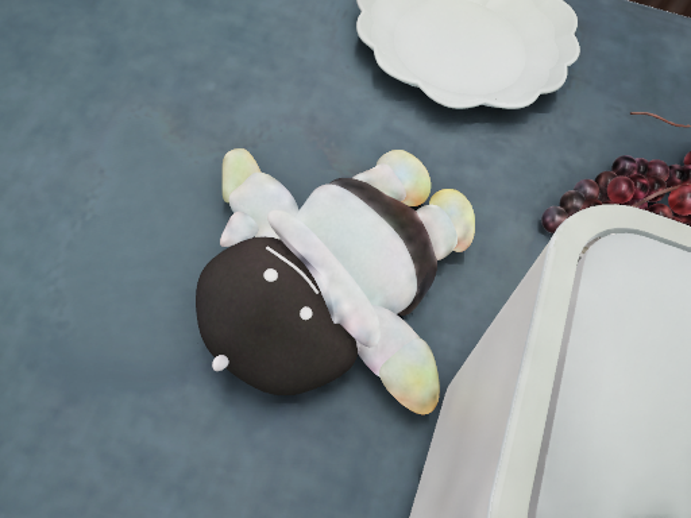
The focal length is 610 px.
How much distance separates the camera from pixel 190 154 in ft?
1.308

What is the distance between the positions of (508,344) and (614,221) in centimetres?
5.4

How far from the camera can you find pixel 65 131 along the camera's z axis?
15.64 inches

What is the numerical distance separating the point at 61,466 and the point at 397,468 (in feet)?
0.548

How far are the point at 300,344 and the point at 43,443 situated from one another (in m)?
0.140

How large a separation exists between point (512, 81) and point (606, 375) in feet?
1.074

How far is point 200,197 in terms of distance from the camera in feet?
1.258

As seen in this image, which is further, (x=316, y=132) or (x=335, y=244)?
(x=316, y=132)

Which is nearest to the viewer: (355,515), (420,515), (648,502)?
(648,502)

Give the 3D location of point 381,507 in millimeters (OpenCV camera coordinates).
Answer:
(18, 124, 306)

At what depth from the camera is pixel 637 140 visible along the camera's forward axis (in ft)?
1.459

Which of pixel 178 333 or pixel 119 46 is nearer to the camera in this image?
pixel 178 333

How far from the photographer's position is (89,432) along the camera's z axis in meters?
0.310

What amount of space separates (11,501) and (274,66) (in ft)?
1.034

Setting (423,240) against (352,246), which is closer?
(352,246)

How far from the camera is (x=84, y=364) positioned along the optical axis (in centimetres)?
32.6

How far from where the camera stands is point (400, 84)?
448 mm

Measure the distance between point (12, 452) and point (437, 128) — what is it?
322 millimetres

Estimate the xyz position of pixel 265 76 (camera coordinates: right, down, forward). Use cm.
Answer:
(-5.7, -13.1, 43.8)

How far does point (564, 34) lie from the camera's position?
46.1cm

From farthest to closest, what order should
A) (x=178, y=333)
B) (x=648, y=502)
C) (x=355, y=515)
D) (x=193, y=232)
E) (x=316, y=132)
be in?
(x=316, y=132), (x=193, y=232), (x=178, y=333), (x=355, y=515), (x=648, y=502)

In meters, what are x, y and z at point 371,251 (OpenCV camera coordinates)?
(0.014, -0.004, 0.323)

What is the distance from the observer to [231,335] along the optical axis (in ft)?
0.936
